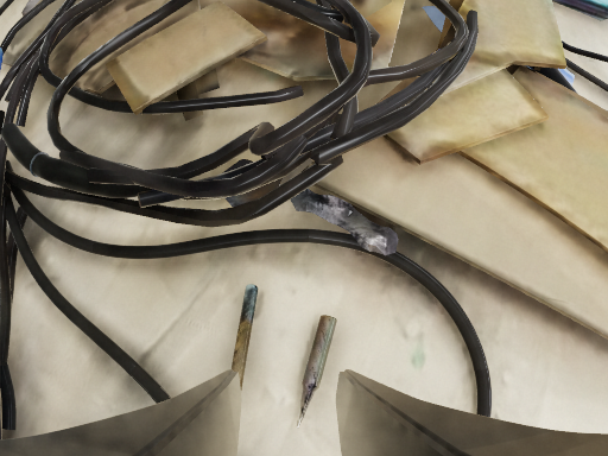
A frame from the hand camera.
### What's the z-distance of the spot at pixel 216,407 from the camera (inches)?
around 2.4 in

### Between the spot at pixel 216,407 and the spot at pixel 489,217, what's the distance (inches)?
around 5.0 in

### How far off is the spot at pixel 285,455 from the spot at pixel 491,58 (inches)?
around 7.1 in

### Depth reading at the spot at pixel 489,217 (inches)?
around 5.9 in

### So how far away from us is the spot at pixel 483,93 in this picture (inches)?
around 6.4 in

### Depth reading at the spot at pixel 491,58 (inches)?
around 6.4 in

